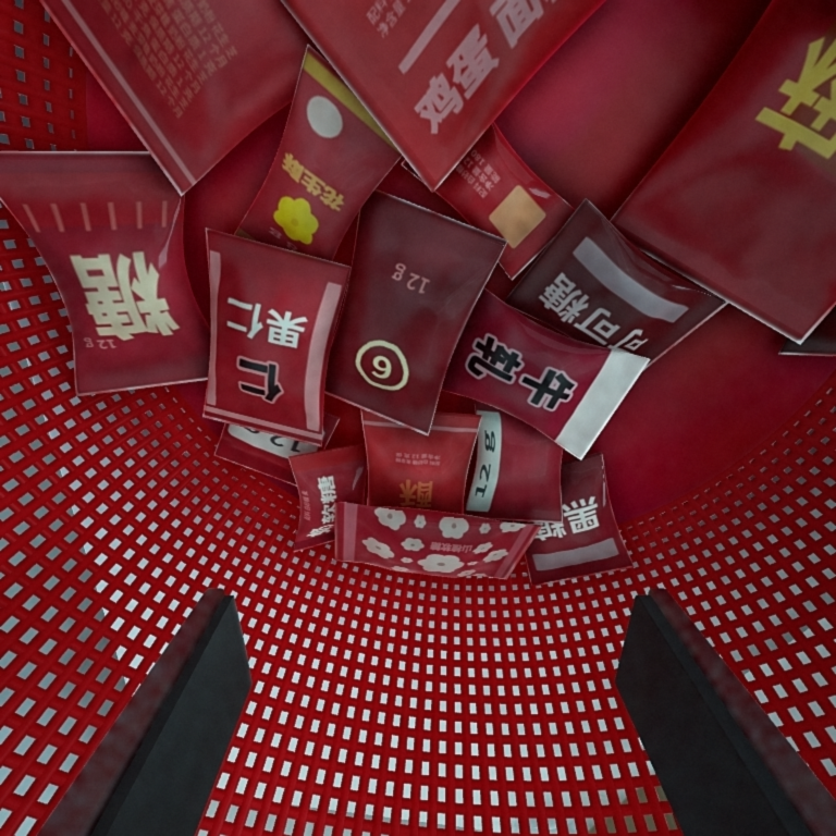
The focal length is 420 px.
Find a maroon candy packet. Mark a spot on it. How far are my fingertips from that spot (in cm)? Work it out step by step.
Where the fingertips would meet: pixel (435, 639), depth ≈ 9.9 cm
Maroon candy packet: pixel (417, 262), depth ≈ 11.4 cm
Ahead = object depth - fingertip depth = 11.4 - 9.9 = 1.5 cm
Right of the fingertips ≈ -0.4 cm
Down from the fingertips ≈ -9.3 cm
Total distance = √(ahead² + right² + down²) = √(1.5² + (-0.4)² + (-9.3)²) = 9.4 cm
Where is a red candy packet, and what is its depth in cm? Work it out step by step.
Pixel: (130, 226)
Edges: (83, 151), (129, 389)
Apparent span = √((129 - 83)² + (389 - 151)²) = 242 px
Real span ≈ 6.4 cm
Distance = focal length × real span / apparent span = 420 × 6.4 / 242 = 11.1 cm
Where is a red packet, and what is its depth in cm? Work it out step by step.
Pixel: (427, 545)
Edges: (335, 531), (523, 553)
Apparent span = √((523 - 335)² + (553 - 531)²) = 189 px
Real span ≈ 7.1 cm
Distance = focal length × real span / apparent span = 420 × 7.1 / 189 = 15.8 cm
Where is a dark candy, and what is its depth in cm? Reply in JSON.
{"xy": [573, 293], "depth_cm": 11.7}
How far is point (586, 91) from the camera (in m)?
0.10
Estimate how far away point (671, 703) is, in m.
0.08
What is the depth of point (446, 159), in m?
0.10
